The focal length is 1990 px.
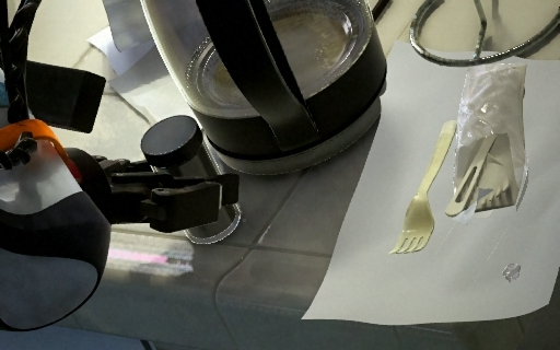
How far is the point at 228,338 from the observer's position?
4.720 feet

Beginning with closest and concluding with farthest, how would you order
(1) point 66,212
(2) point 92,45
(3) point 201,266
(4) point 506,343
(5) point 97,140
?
(1) point 66,212, (4) point 506,343, (3) point 201,266, (5) point 97,140, (2) point 92,45

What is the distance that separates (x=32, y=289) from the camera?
1.139 metres

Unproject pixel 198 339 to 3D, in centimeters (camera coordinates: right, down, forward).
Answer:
(-6.0, 12.1, 146.0)

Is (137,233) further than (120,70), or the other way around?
(120,70)

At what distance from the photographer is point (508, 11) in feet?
5.116

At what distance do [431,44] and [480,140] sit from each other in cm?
16.2

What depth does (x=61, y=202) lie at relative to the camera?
114.8 centimetres

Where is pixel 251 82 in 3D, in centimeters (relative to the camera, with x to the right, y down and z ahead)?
(-2.0, -6.4, 137.0)

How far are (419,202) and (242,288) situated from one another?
13.9 centimetres

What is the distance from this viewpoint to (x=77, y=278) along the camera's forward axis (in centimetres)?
115.4

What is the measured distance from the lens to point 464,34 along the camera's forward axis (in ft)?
5.108

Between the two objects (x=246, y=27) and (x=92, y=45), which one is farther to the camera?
(x=92, y=45)

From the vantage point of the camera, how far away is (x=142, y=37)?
1.683 meters

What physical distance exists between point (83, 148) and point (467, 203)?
15.40 inches

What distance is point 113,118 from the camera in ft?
5.404

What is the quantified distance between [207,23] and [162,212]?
131 mm

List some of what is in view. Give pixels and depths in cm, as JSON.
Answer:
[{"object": "metal wire stand", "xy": [419, 14], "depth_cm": 158.8}, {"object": "cream plastic fork", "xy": [421, 213], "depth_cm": 138.6}]
